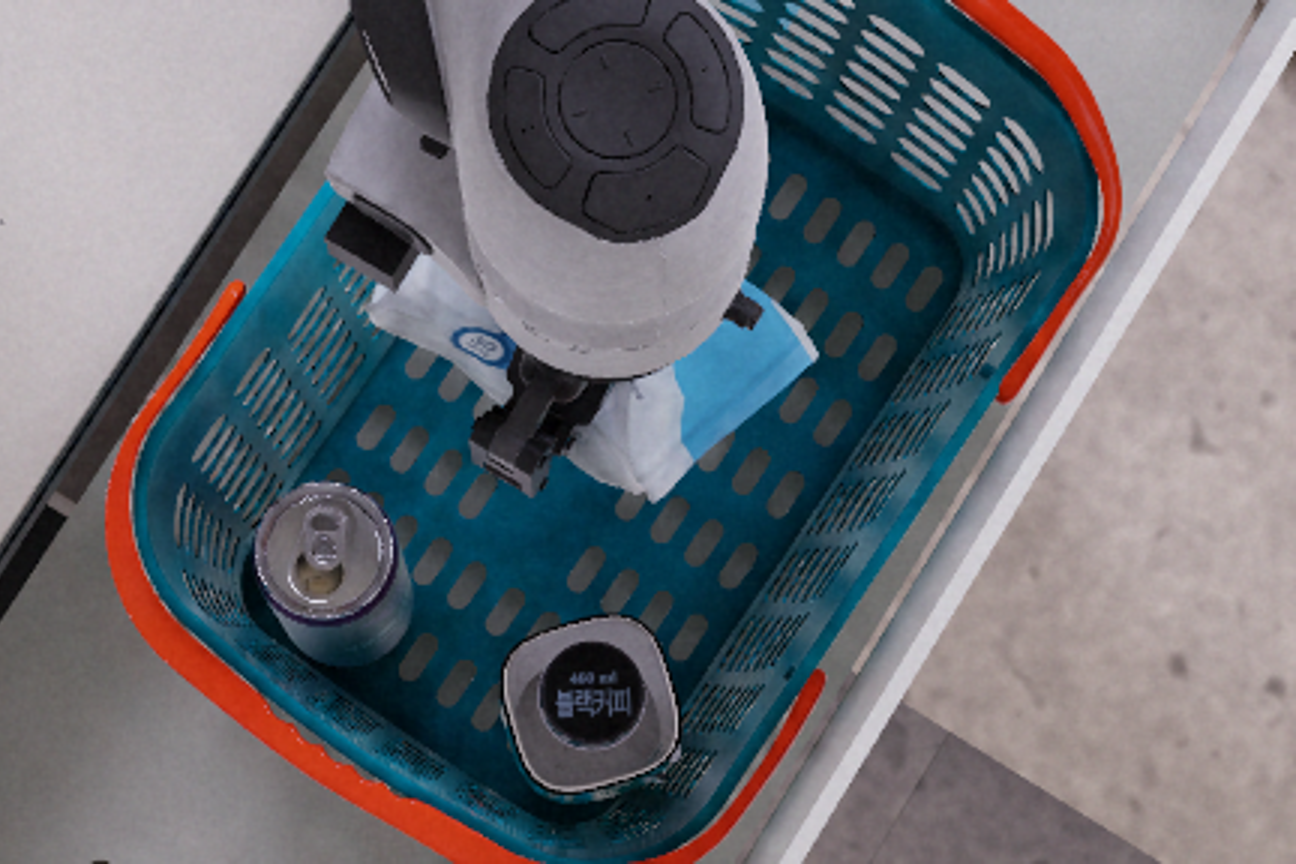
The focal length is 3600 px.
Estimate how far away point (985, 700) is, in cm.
217.9
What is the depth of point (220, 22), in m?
1.426
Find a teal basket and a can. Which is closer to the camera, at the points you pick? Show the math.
Teal basket: at (397, 715), depth: about 151.9 cm
Can: at (367, 592), depth: about 137.5 cm
Depths: 137.5 < 151.9
Closer: can
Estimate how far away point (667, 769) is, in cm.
144.9
